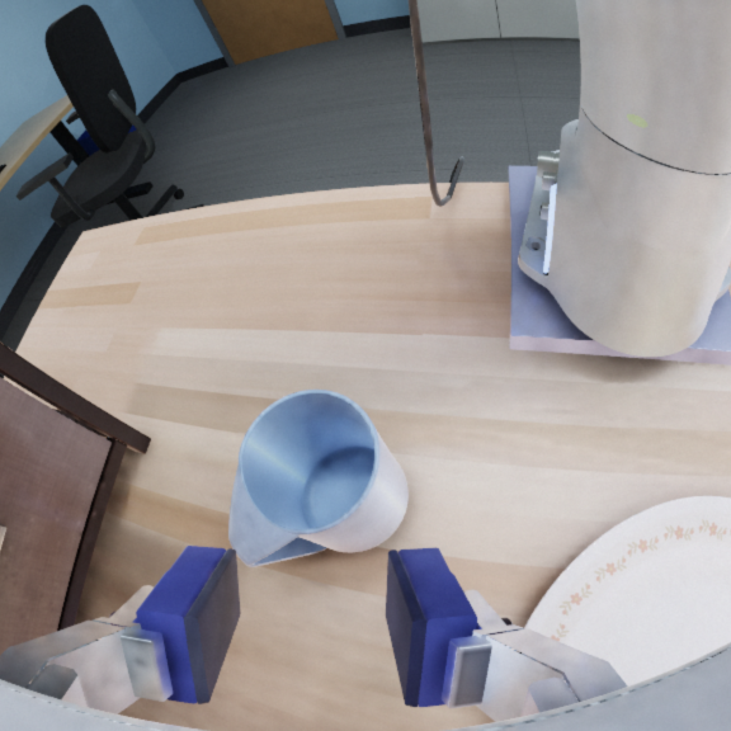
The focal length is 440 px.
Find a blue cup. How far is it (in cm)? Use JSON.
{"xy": [279, 503], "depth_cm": 26.9}
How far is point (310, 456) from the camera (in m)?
0.309
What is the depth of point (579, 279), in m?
0.262
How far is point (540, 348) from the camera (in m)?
0.315
